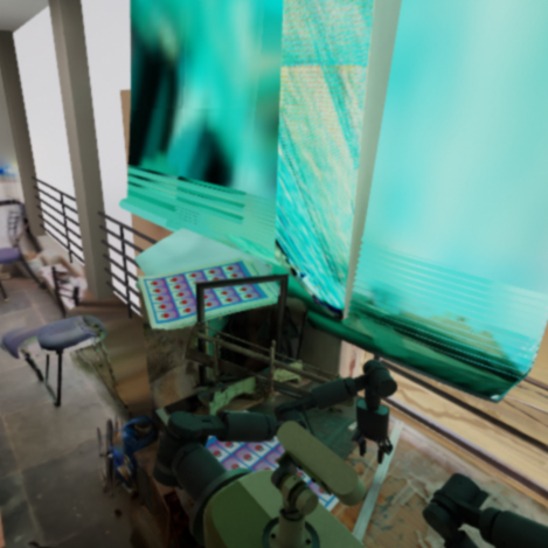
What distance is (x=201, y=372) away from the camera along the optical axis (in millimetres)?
1732

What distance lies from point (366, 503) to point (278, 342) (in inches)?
26.78

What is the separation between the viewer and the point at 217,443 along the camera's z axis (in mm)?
1465

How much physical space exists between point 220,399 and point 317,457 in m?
0.967

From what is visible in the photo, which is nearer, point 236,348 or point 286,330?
point 236,348

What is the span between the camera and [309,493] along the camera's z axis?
0.620 m

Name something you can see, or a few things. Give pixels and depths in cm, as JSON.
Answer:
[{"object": "green paper cutter", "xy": [234, 392], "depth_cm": 159.4}, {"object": "long steel ruler", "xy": [381, 469], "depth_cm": 140.6}, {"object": "blue plastic bag", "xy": [136, 438], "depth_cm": 217.6}]

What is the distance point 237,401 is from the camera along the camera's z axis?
5.486ft

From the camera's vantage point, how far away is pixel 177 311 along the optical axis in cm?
164.2

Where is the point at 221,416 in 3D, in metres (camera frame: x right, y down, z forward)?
(-0.133, 0.357, 1.054)

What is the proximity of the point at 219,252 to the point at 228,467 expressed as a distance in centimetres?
104.8

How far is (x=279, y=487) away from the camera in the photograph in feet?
2.119

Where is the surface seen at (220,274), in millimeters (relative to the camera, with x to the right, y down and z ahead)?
(-240, 8, 1873)

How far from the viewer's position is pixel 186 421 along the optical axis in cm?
98.4

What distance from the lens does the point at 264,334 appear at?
5.561 feet

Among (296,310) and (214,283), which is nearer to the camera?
(214,283)

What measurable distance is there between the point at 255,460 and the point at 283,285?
62.4cm
